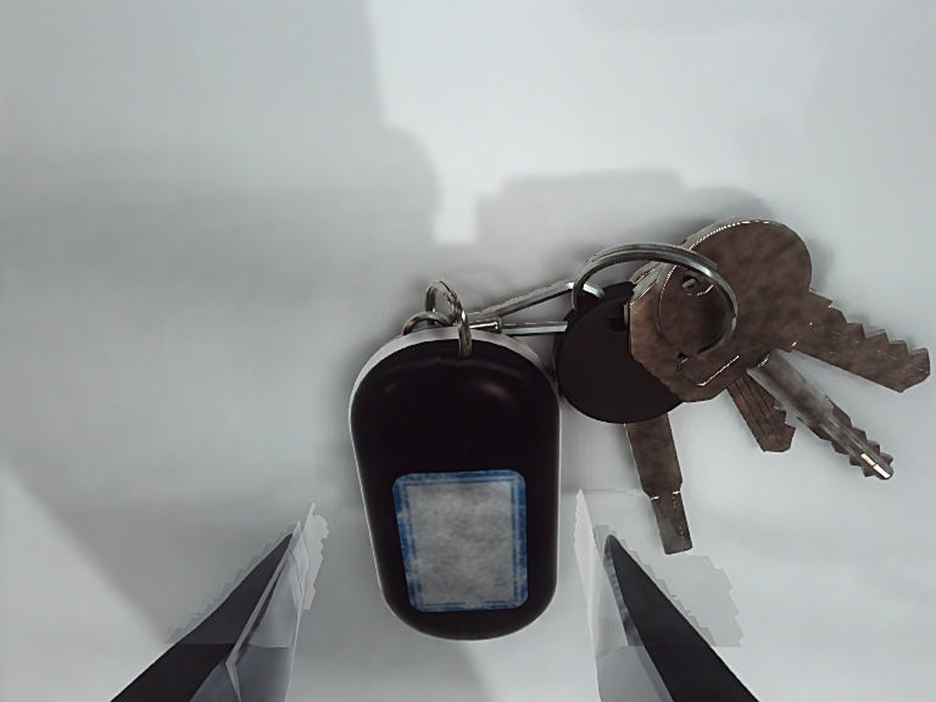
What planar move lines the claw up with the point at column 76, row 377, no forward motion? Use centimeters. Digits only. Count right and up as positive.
[-6.7, 2.3]

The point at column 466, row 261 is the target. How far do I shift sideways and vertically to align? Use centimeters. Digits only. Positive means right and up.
[0.3, 4.5]

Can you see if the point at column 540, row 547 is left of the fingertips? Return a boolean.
false

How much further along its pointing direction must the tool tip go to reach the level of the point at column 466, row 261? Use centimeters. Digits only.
1.9

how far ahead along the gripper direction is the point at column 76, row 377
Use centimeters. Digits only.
1.9

